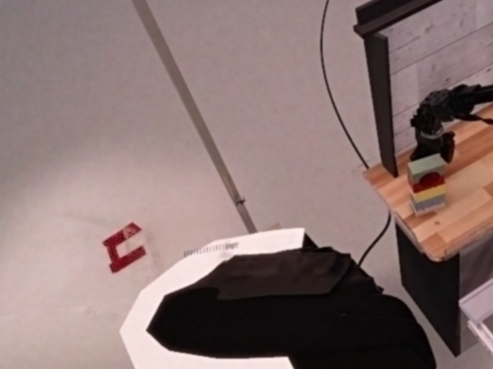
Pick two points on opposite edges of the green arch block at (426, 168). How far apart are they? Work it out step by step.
Physical size ~ 6.5 cm
Opposite edges: (408, 174), (443, 163)
Apparent size = sqrt((443 - 408)**2 + (174 - 163)**2) = 37 px
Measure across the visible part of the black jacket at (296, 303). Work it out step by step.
Physical size ~ 47.9 cm
Opposite edges: (165, 295), (411, 311)
Apparent size = sqrt((411 - 165)**2 + (311 - 295)**2) = 247 px
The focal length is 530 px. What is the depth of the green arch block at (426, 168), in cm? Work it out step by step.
Distance = focal length * physical size / apparent size = 530 * 6.5 / 37 = 93.1 cm
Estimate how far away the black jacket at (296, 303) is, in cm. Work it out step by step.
Distance = focal length * physical size / apparent size = 530 * 47.9 / 247 = 102.8 cm
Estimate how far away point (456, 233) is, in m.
0.985
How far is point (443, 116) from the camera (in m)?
0.866
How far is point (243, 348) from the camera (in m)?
0.946
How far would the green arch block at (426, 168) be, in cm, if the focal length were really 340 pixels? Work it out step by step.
Distance = focal length * physical size / apparent size = 340 * 6.5 / 37 = 59.7 cm
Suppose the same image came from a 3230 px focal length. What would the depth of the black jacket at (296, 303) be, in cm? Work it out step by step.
Distance = focal length * physical size / apparent size = 3230 * 47.9 / 247 = 626.4 cm
